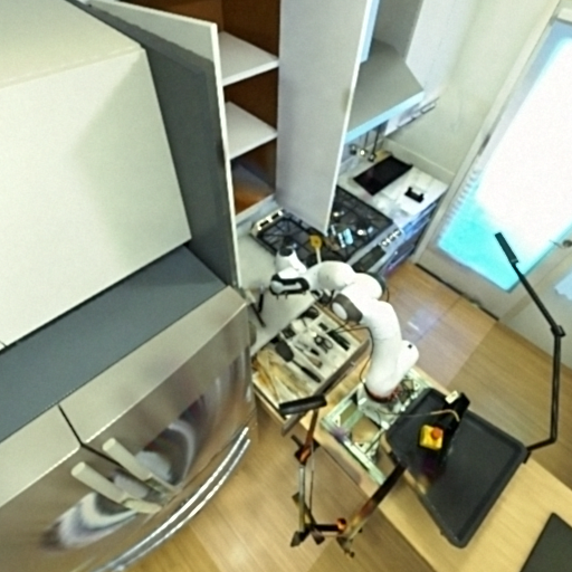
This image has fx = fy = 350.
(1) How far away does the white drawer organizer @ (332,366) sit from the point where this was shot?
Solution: roughly 188 cm
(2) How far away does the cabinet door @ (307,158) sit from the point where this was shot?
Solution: roughly 133 cm
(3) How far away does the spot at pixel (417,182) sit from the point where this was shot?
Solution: roughly 261 cm
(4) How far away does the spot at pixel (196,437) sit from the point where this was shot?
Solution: roughly 116 cm
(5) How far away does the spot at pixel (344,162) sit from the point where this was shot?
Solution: roughly 255 cm
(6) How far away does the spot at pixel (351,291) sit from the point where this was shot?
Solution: roughly 120 cm
